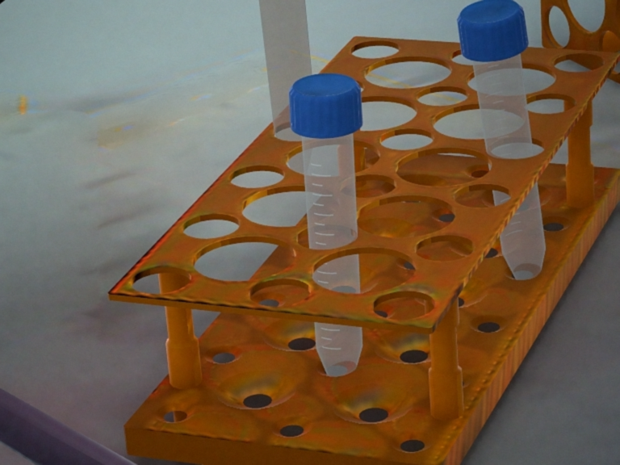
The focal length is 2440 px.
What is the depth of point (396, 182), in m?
0.77
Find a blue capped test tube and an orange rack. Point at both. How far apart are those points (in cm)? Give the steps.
Blue capped test tube: pixel (324, 179), depth ≈ 71.9 cm
Orange rack: pixel (454, 420), depth ≈ 71.9 cm
Gap in the image plane ≈ 8.0 cm
Depth gap = 71.9 - 71.9 = 0.0 cm
Straight-line distance = √(gap in the image plane² + depth gap²) = √(8.0² + 0.0²) = 8.0 cm
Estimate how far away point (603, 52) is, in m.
0.86
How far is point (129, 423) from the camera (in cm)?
73.1
